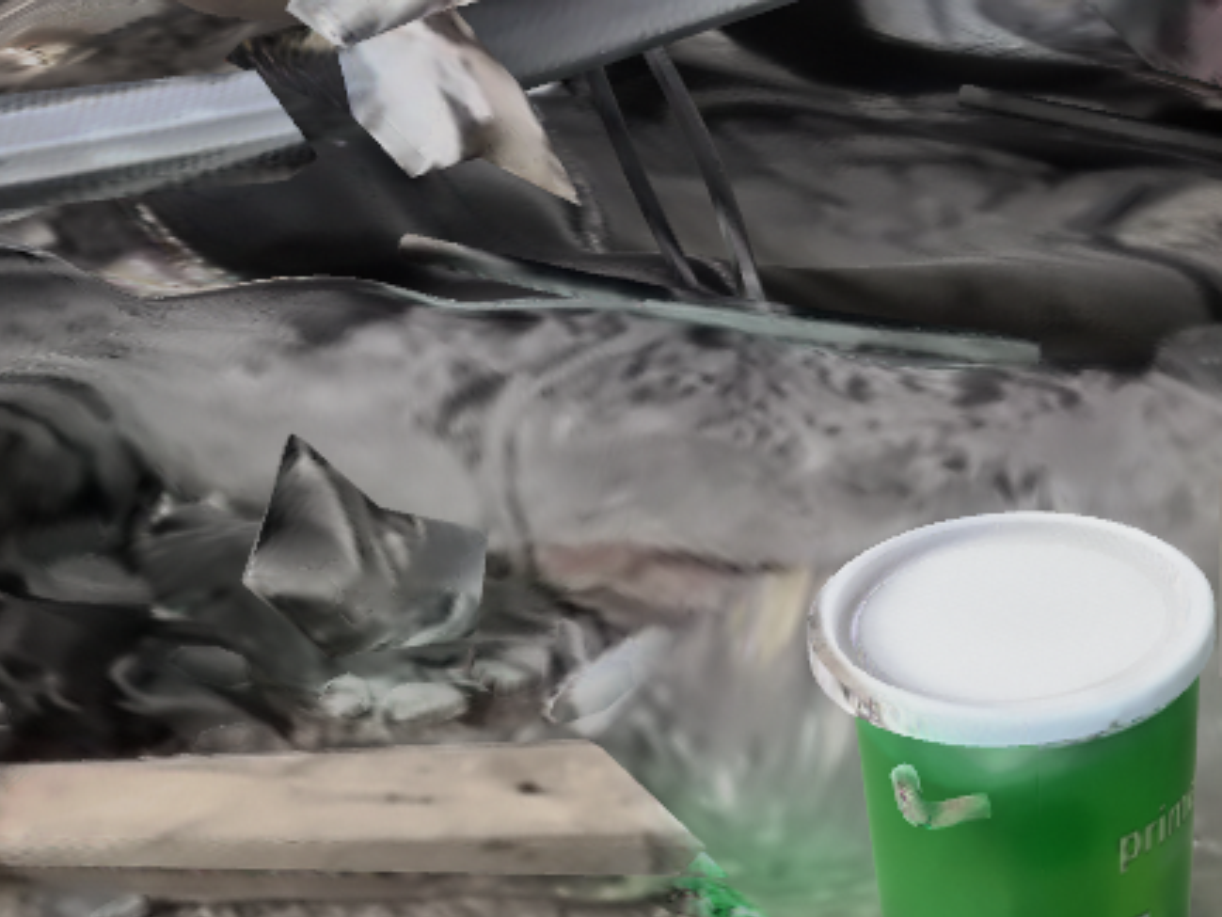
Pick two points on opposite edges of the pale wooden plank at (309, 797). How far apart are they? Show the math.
Physical span ≈ 6.9 cm
Edges: (308, 868), (310, 750)
Span in the image = sqrt((310 - 308)^2 + (868 - 750)^2) = 118 px
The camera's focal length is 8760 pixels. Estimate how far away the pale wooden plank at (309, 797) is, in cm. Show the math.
Depth = focal length * physical span / span in the image = 8760 * 6.9 / 118 = 512.2 cm
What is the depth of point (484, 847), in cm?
488.2
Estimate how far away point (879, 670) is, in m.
4.666
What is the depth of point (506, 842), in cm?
487.8
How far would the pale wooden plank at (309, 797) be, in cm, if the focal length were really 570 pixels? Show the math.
Depth = focal length * physical span / span in the image = 570 * 6.9 / 118 = 33.3 cm
